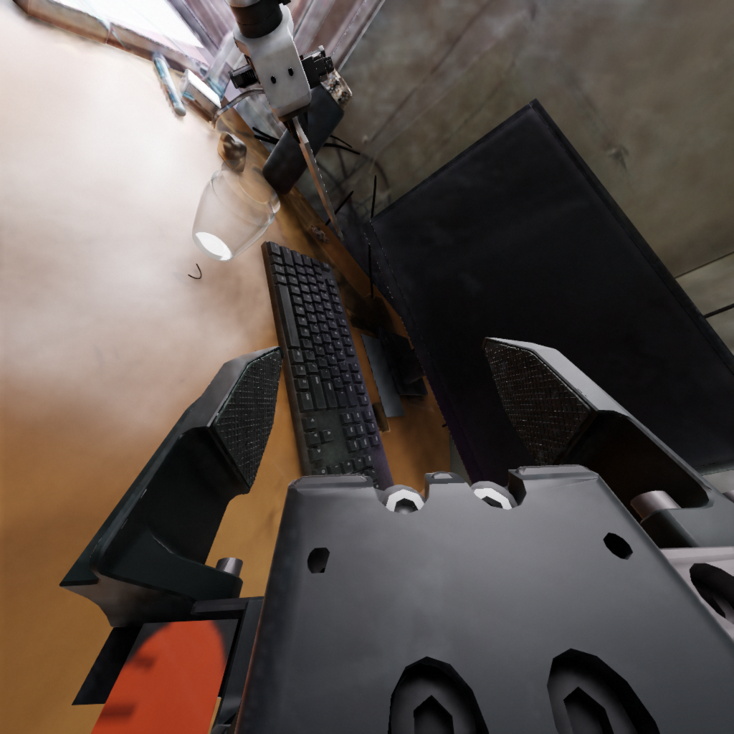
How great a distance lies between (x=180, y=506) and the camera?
0.172 feet

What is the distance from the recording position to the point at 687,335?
0.29 m

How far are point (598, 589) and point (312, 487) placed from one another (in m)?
0.03

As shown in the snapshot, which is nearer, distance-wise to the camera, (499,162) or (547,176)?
(547,176)

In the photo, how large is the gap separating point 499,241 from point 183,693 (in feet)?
1.55

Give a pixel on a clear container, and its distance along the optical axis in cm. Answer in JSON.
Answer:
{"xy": [229, 211], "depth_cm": 27.1}

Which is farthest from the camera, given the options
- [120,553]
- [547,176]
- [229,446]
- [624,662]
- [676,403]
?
[547,176]

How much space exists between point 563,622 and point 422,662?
0.036 ft

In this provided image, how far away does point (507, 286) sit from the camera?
0.37 m

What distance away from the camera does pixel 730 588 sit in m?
0.03

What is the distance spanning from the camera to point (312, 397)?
0.33 meters

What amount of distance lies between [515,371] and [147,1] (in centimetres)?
79.3

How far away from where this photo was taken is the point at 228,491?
0.07m

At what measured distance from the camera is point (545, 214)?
14.13 inches

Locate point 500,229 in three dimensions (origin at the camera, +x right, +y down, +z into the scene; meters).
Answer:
(0.202, -0.208, 0.382)

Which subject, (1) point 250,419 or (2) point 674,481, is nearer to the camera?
(2) point 674,481

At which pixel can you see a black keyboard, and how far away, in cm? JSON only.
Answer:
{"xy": [347, 423], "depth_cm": 34.6}

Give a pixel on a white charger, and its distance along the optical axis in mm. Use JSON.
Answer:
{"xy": [190, 92], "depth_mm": 412}

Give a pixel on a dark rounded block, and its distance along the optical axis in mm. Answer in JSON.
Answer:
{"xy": [227, 146], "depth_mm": 421}

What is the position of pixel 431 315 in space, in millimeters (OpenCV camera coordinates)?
(106, -86, 417)

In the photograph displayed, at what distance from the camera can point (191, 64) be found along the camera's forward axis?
1.476ft
